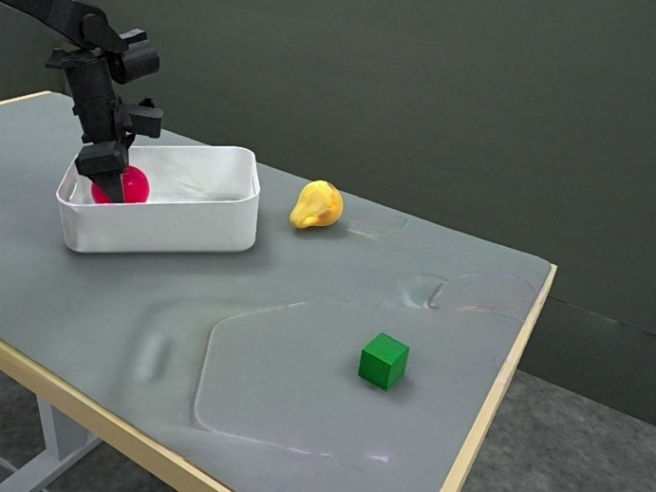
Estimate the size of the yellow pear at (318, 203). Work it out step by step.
Actual size ≈ 7.5 cm
Endpoints: (296, 205), (342, 201)
Size in pixels = √((342 − 296)² + (205 − 201)²) = 46 px
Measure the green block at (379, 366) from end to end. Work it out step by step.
Actual size ≈ 5.7 cm
Endpoints: (370, 383), (395, 340)
Size in pixels = √((395 − 370)² + (383 − 340)²) = 50 px
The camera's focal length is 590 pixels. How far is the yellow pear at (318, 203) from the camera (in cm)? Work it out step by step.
Depth = focal length × actual size ÷ size in pixels = 590 × 7.5 ÷ 46 = 96.2 cm
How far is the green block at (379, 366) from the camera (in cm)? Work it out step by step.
Depth = focal length × actual size ÷ size in pixels = 590 × 5.7 ÷ 50 = 67.3 cm
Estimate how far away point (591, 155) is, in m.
1.527
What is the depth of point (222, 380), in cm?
65.6
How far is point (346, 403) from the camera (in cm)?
64.5
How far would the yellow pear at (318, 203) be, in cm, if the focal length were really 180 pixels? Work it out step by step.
Depth = focal length × actual size ÷ size in pixels = 180 × 7.5 ÷ 46 = 29.3 cm
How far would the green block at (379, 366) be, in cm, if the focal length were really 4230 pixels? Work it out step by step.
Depth = focal length × actual size ÷ size in pixels = 4230 × 5.7 ÷ 50 = 482.2 cm
